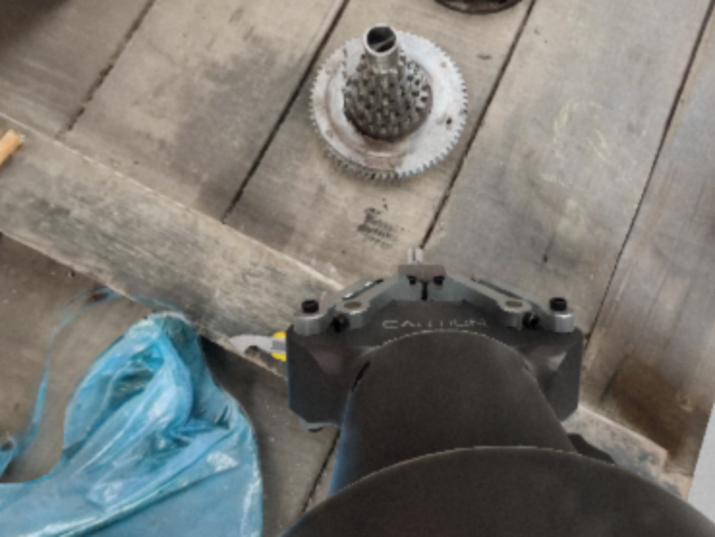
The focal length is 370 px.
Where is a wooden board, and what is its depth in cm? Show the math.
Location: (107, 217)
Opposite edges: (81, 274), (129, 178)
Size in the image = √((129 - 81)² + (274 - 178)²) = 107 px
True size ≈ 7.1 cm
Depth = focal length × true size / size in the image = 370 × 7.1 / 107 = 24.6 cm
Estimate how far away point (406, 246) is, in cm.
27.6
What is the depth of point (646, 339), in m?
0.268
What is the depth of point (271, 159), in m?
0.285
